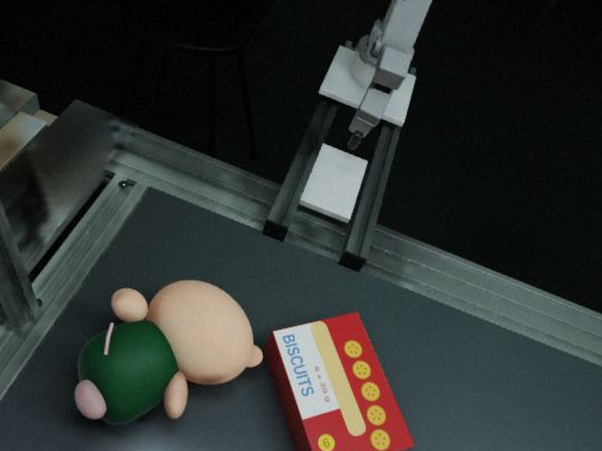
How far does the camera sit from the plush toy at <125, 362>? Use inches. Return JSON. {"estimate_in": 17.5}
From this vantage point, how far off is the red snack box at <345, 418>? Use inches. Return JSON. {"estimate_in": 19.7}
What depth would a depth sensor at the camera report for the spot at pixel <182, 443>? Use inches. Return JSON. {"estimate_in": 19.6}
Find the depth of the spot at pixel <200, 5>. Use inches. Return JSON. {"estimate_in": 48.7}
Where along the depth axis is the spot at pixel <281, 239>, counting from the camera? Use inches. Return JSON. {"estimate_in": 26.2}
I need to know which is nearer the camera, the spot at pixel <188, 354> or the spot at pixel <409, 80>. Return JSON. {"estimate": "spot at pixel <188, 354>"}
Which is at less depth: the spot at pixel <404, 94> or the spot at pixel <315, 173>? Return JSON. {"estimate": "spot at pixel <315, 173>"}
